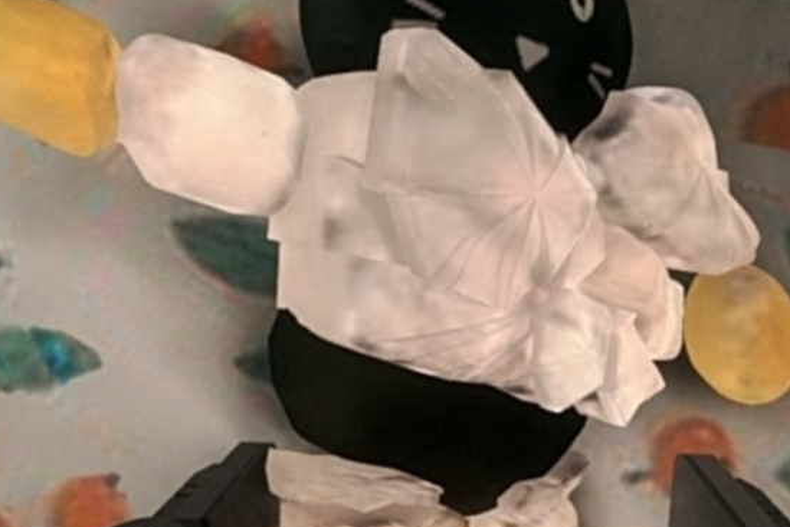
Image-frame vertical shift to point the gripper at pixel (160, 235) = Up.
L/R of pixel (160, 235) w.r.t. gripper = Left.
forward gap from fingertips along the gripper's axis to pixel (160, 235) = 0.042m.
